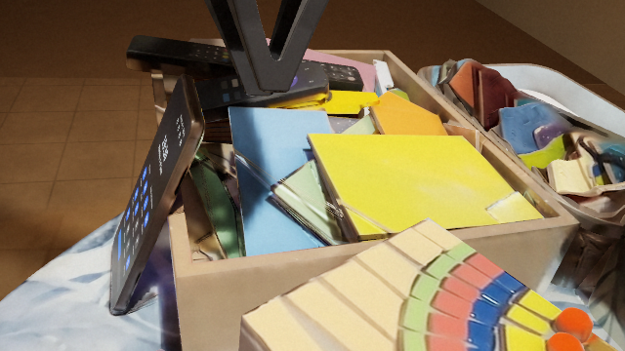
Please report the distance between the lens and the black smartphone at [183, 111]. [mm] Just the number.
Answer: 302
Depth to the green tile shard at [210, 199], please. [mm] Just the number.
Answer: 387
Tell me the distance from the viewpoint to the spot at [329, 222]. [mm] Just the number.
Answer: 341
Say which is more distant from the camera: the spot at [362, 132] or the spot at [331, 262].
Answer: spot at [362, 132]
the camera and the spot at [7, 142] more than 4000 millimetres apart? (yes/no)
Answer: no
From this vantage point, how far off is the spot at [147, 239], in mm? Just the number.
Answer: 311
